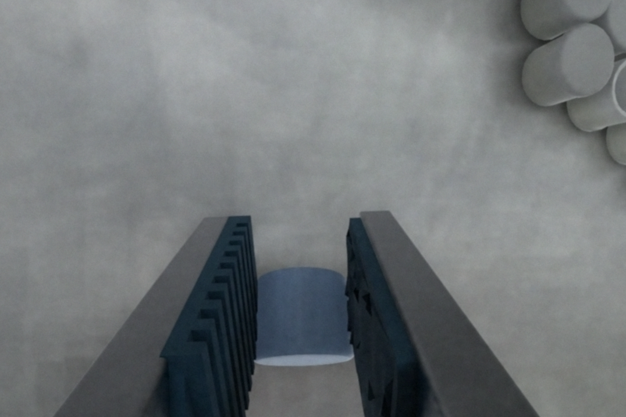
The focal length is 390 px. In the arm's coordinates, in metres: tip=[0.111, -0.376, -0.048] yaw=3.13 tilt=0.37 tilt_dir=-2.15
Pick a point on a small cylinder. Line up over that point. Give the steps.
Small cylinder: at (565, 70)
Spot straight below the gripper: (271, 249)
Offset right in the image ≈ 0.088 m
Offset up in the image ≈ 0.050 m
Image right, in the arm's axes = (cos(yaw), sin(yaw)) = (cos(3.13), sin(3.13)) = (-1.000, 0.012)
Image up, in the arm's axes = (-sin(yaw), cos(yaw)) = (-0.012, -1.000)
Move = offset right × image right + offset up × image up = 0.088 × (-1.000, 0.012) + 0.050 × (-0.012, -1.000) = (-0.089, -0.049) m
New position = tip + move = (0.111, -0.376) + (-0.089, -0.049) = (0.022, -0.425) m
Distance to move = √((-0.089)² + (-0.049)²) = 0.102 m
Lined up already (within 0.02 m)? 0.102 ≥ 0.02, so no
